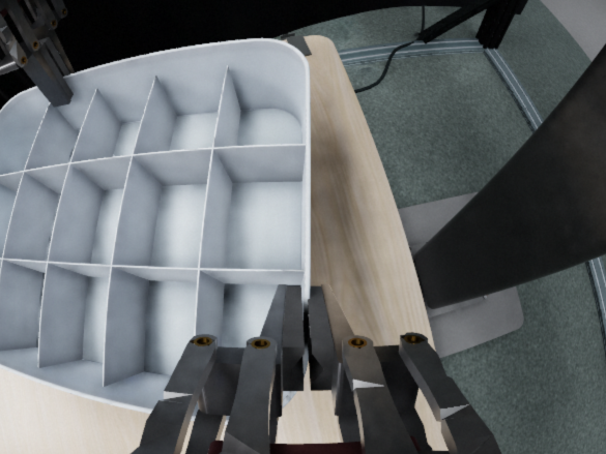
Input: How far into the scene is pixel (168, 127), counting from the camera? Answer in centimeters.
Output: It's roughly 25.9 cm from the lens.
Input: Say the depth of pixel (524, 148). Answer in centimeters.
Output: Depth: 32.3 cm.
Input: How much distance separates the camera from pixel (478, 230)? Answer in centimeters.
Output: Somewhere near 47.8 cm.
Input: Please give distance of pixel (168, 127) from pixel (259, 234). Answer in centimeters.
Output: ~12.6 cm
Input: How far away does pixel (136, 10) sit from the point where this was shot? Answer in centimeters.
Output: Pixel (136, 10) sits about 83.7 cm away.
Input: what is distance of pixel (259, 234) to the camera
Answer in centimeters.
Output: About 23.6 cm from the camera.
